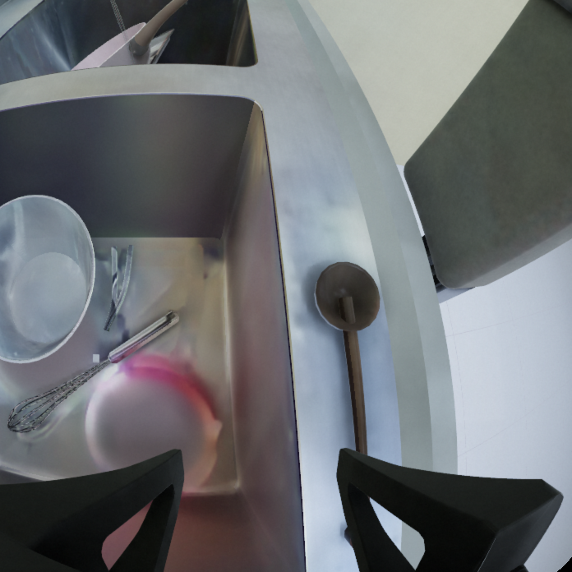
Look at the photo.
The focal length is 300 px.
1. does the metal whisk at (x=133, y=343) fall within 900 millimetres of gripper tips
yep
2. how far the dark brown spoon at (x=343, y=290) from gripper fingers
Report lengths in mm.
around 136 millimetres
3. How much should the claw move across and up or down to aim at the spot at (x=150, y=199)? Report lengths in mm.
left: 155 millimetres, up: 173 millimetres
